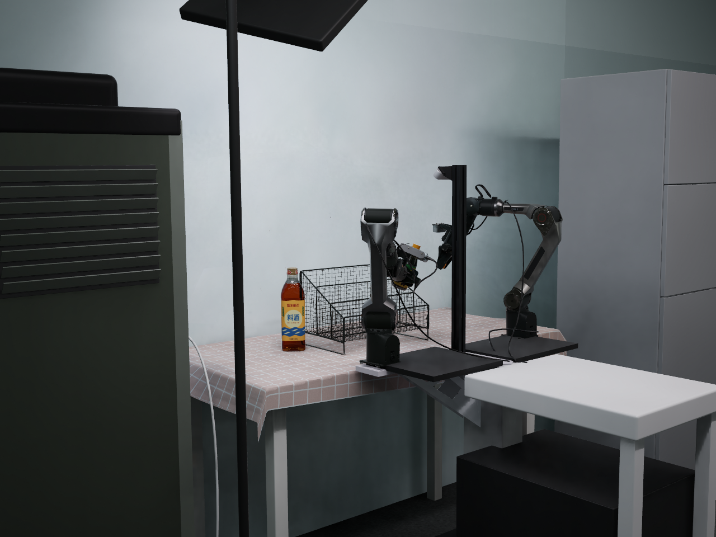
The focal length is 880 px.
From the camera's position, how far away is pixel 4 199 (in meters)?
1.985

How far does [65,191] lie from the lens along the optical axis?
2063mm

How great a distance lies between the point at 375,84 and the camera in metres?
3.236

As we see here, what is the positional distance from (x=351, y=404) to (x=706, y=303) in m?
1.398

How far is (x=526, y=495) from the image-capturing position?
2.234m

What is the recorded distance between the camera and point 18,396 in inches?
80.54

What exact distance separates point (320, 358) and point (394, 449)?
0.960 m

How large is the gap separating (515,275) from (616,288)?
621 millimetres

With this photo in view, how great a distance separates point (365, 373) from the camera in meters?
2.444

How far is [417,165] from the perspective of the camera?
340.7 centimetres

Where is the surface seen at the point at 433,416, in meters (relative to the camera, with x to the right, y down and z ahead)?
(0.295, 0.581, 3.457)

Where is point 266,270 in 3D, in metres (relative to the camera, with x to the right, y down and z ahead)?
(-0.311, 0.007, 2.991)

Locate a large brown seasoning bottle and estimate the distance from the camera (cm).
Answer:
(295, 290), 271.7 cm

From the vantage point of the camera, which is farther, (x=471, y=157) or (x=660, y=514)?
(x=471, y=157)

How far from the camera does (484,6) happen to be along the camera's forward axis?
3.576 m

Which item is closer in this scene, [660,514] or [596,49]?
[660,514]

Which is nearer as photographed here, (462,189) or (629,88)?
(462,189)

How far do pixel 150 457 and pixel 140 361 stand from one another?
25.6 cm

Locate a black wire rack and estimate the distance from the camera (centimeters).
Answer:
(331, 331), 272.0 centimeters
